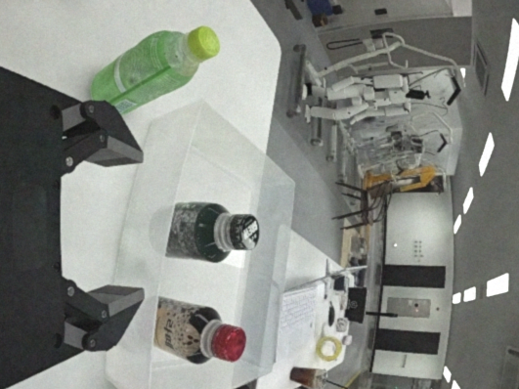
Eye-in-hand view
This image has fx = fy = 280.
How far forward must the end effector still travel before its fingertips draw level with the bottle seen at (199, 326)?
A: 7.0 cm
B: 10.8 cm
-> B
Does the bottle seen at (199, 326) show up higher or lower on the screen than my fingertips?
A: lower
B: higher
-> A
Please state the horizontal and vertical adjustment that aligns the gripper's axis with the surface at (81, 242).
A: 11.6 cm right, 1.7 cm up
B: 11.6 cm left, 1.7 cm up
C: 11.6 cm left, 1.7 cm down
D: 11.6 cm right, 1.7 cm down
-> C
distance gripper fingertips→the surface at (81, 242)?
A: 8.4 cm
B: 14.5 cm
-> B
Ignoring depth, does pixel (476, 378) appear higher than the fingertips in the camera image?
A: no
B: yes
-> A
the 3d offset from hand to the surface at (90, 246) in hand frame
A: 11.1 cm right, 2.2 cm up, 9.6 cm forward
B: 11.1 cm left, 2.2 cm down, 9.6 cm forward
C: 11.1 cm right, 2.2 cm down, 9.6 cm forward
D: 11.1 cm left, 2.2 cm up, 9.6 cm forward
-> B
